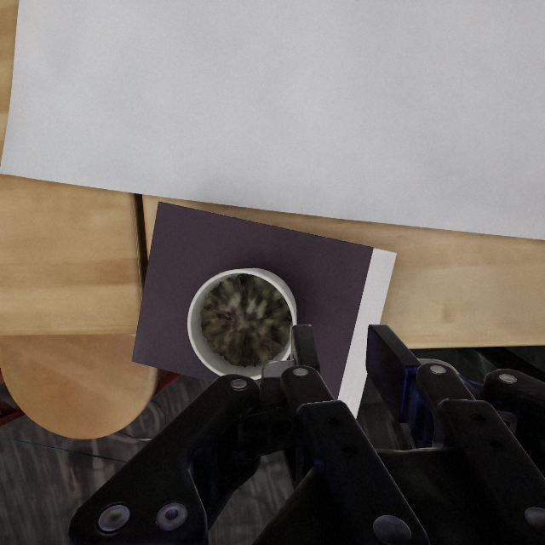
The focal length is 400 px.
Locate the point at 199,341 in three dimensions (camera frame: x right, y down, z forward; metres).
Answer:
(-0.056, 0.054, 0.309)

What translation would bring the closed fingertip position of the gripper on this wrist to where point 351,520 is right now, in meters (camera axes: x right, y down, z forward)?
(-0.014, 0.010, -0.101)

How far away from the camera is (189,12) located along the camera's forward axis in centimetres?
38.2

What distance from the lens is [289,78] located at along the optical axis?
0.376 m

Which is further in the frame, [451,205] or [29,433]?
[29,433]

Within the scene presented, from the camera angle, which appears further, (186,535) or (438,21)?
(438,21)

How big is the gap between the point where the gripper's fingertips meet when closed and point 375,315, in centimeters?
18.2

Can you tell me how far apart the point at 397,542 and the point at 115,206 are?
16.27 inches

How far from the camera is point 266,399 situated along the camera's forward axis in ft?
0.377

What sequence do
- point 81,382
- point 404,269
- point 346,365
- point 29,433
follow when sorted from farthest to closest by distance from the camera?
point 29,433
point 81,382
point 404,269
point 346,365

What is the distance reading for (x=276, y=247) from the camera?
13.50 inches

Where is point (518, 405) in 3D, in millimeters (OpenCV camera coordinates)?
(67, 36, 110)

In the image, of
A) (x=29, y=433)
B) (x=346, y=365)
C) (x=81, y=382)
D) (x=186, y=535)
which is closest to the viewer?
(x=186, y=535)

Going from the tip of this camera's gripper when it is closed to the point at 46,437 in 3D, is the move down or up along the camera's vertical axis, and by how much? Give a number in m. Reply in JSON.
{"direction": "down", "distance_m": 0.620}

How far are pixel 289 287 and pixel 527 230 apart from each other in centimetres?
22.2

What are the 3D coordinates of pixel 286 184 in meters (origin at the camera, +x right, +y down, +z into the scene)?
(0.013, -0.085, 0.385)

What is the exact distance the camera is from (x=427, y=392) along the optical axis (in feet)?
0.366

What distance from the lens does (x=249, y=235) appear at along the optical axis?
0.345m

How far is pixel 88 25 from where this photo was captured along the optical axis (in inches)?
15.59

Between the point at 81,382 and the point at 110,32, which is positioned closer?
the point at 110,32

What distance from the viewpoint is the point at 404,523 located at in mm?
65

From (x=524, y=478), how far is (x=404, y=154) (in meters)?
0.337

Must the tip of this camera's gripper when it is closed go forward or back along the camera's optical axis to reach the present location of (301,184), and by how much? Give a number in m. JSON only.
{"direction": "forward", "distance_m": 0.216}

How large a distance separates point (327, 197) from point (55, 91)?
0.295 metres

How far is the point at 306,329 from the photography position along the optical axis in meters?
0.156

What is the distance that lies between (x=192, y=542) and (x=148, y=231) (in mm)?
374

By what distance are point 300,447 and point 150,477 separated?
0.035 meters
